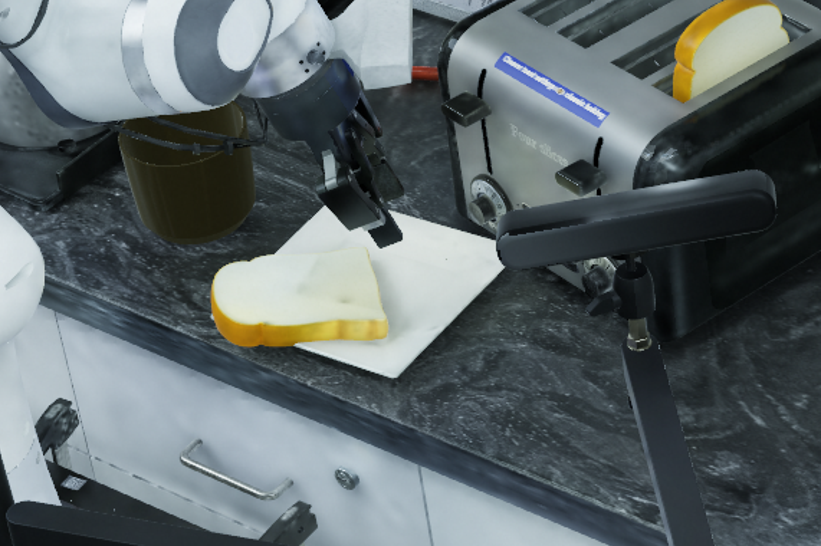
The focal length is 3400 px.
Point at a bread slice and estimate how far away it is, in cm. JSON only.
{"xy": [272, 289], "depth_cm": 271.0}
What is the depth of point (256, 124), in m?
2.97
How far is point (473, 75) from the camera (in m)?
2.68
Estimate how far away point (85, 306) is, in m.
2.82
